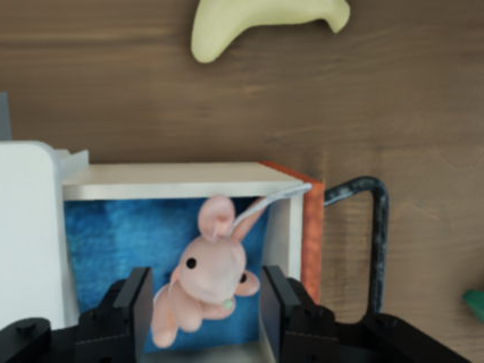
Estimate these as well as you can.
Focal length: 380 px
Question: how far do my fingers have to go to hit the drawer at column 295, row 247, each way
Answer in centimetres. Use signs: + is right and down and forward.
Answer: (+4.0, -1.1, +2.3)

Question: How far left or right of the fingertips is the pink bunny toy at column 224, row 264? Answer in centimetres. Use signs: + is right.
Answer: +0.8

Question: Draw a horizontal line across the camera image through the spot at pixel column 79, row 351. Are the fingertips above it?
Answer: yes

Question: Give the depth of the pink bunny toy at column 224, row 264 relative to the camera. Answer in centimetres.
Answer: 16.6

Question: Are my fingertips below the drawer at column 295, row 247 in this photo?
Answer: yes

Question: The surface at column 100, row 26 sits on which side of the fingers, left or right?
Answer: left

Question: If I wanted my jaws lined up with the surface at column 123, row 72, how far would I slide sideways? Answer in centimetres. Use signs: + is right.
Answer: -5.0

